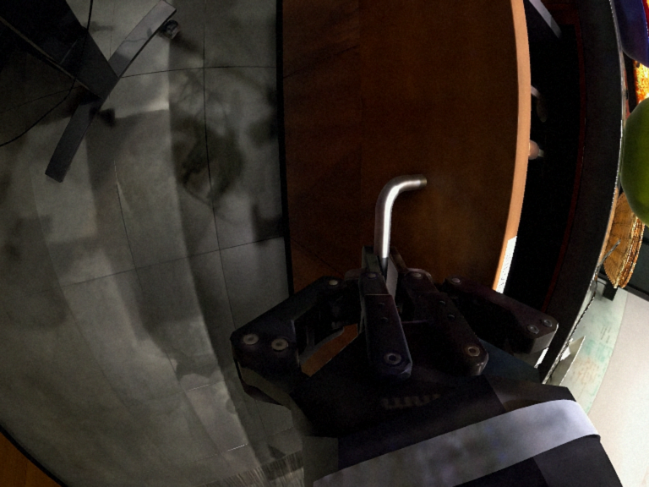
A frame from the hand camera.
Input: What is the distance between pixel x=184, y=111 and the wicker basket at x=635, y=238, measured point to point in inches? Digits only.
Output: 46.1
Input: Could you estimate how far the wicker basket at x=635, y=238 is from the camera in inches? Digits only.
Output: 12.0
Input: Which sits in front relative to the camera, pixel x=401, y=63 or pixel x=157, y=139?
Output: pixel x=401, y=63
Input: Estimate the depth separation of pixel x=92, y=407 relative to pixel x=404, y=220. In inches, please. Digits only.
Output: 24.0
Input: What's the distance from my viewpoint to pixel x=315, y=8 in inches? Digits only.
Output: 20.6
Input: How far away does pixel x=462, y=268 sit from the point where this was shot in inches? Digits only.
Output: 5.7
Input: Can you estimate how far pixel x=92, y=407 is from pixel x=157, y=139 in inches? Digits only.
Output: 45.0
